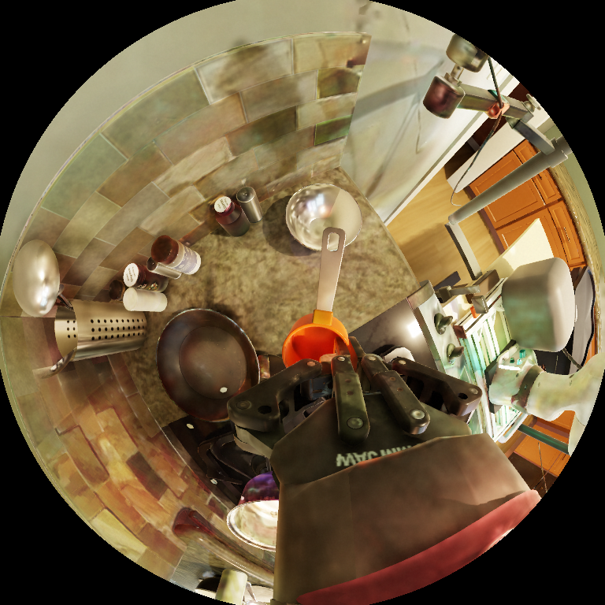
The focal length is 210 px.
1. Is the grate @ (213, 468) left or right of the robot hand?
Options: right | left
left
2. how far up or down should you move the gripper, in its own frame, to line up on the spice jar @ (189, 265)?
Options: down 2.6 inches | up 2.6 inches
up 2.6 inches
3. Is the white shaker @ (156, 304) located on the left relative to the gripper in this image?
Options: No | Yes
Yes
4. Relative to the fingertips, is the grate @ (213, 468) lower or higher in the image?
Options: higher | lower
lower
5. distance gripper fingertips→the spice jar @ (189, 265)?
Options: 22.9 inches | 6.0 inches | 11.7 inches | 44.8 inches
11.7 inches
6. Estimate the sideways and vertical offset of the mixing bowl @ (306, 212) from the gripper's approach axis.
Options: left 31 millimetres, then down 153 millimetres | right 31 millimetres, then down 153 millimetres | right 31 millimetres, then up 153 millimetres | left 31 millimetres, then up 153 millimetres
left 31 millimetres, then up 153 millimetres
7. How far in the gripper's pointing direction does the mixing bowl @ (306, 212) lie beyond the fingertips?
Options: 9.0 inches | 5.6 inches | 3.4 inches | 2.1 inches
9.0 inches
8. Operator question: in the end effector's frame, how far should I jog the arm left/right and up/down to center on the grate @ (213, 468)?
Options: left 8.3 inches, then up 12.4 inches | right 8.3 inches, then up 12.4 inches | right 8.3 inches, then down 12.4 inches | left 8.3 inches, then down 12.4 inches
left 8.3 inches, then down 12.4 inches
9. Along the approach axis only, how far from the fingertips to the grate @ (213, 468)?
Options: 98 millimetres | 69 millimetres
69 millimetres
